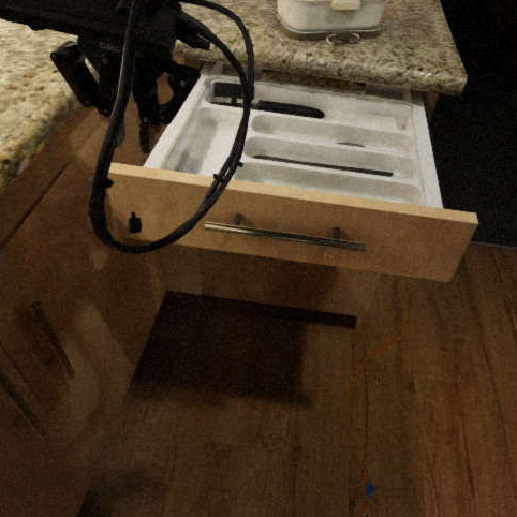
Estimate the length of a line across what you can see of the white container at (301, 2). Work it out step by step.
Physical span: about 18.8 cm
Edges: (278, 2), (385, 2)
Span in the image = 385 - 278 = 107 px
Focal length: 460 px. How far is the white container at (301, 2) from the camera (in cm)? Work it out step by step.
Depth = focal length * physical span / span in the image = 460 * 18.8 / 107 = 80.8 cm
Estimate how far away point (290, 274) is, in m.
1.19
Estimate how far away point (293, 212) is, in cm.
57.3
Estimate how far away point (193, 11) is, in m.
0.85
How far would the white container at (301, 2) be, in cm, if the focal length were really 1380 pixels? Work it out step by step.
Depth = focal length * physical span / span in the image = 1380 * 18.8 / 107 = 242.5 cm
